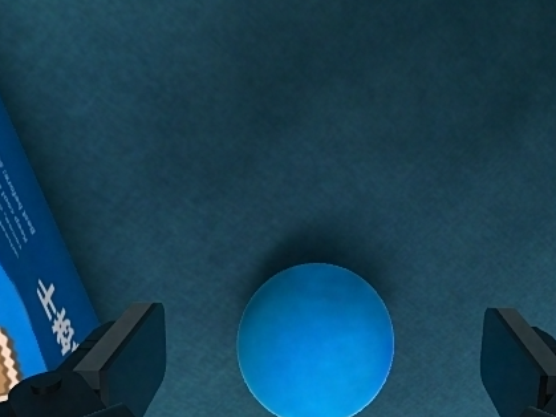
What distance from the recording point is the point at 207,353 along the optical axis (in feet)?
0.836

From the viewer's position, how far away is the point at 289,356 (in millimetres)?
189

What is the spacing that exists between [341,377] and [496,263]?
0.109 m

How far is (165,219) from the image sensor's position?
228 millimetres

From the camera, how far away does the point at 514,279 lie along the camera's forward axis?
254 millimetres

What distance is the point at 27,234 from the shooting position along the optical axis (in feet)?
0.650

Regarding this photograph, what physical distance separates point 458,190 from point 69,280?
0.548 ft

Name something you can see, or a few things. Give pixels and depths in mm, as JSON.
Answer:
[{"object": "blue ball", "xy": [304, 312], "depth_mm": 193}]

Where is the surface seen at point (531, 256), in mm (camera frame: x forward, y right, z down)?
(250, 124, 24)

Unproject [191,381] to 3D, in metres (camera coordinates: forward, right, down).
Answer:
(0.260, -0.040, 0.081)

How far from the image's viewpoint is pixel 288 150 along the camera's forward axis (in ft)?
0.725

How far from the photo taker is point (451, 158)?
22.8cm

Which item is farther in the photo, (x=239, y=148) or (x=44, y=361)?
(x=239, y=148)

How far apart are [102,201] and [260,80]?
80 mm

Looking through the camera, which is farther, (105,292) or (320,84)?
(105,292)

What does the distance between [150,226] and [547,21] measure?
0.606 ft

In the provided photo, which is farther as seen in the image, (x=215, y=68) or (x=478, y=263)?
(x=478, y=263)

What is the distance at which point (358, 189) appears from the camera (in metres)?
0.230
